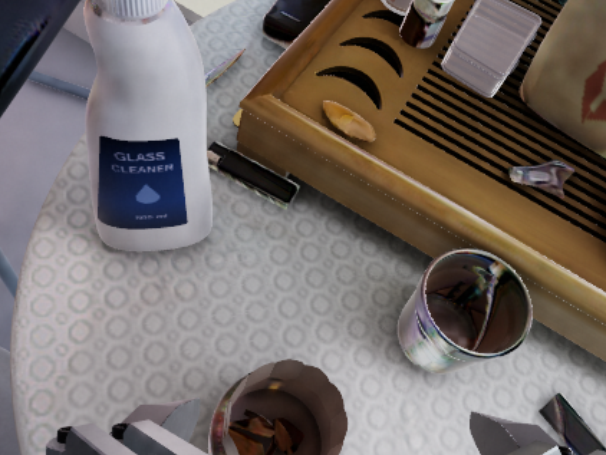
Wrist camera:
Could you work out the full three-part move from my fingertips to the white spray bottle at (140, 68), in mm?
left 84 mm, up 138 mm and forward 24 mm
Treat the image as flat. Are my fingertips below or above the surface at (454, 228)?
below
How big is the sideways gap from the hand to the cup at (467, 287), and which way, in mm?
right 96 mm
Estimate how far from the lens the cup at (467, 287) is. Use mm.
approximately 409 mm
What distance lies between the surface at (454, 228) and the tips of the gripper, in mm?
approximately 198 mm
